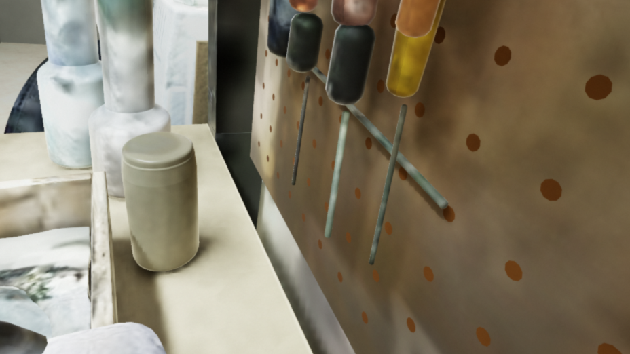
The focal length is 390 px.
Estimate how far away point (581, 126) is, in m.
0.09
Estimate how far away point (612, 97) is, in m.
0.08
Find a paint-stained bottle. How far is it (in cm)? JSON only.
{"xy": [78, 61], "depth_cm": 25.1}
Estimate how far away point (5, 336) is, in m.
0.05
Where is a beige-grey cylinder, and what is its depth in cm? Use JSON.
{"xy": [158, 192], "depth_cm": 16.9}
